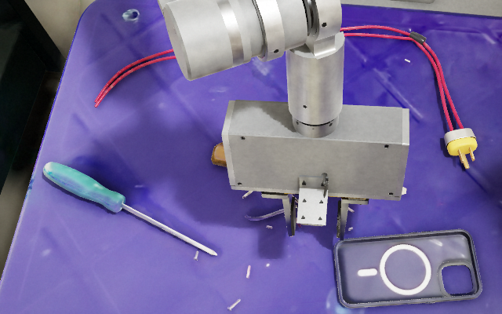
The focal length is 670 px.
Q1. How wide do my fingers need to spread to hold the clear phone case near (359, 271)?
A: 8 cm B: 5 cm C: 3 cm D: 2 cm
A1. A

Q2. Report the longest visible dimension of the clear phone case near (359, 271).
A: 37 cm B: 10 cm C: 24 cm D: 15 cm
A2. D

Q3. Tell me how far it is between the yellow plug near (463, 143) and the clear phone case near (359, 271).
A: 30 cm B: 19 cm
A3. B

